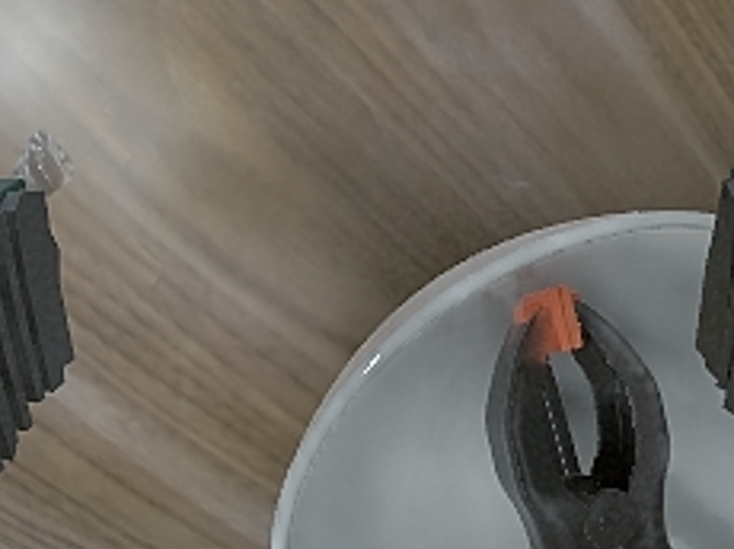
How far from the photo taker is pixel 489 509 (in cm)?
19.4

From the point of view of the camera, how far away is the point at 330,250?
177 millimetres

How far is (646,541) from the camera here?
0.141 m

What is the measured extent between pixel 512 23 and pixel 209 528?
0.168 metres

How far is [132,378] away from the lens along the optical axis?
0.181 m

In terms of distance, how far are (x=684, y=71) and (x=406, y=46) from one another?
0.081m

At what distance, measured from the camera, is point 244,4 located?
0.154 m

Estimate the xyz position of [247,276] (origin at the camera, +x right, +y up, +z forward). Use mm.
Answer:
(-30, -1, 176)

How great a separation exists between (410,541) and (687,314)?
0.313ft

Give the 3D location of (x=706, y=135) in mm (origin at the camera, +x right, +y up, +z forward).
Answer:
(99, 38, 182)

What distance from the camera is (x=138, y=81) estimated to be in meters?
0.156

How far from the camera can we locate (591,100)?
6.84 inches

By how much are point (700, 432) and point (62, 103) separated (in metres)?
0.192

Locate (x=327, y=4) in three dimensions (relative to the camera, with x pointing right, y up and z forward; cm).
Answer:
(-1.0, 6.4, 15.7)

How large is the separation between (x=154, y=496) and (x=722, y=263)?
0.172m

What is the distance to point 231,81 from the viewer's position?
160 millimetres

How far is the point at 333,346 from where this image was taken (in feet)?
0.609
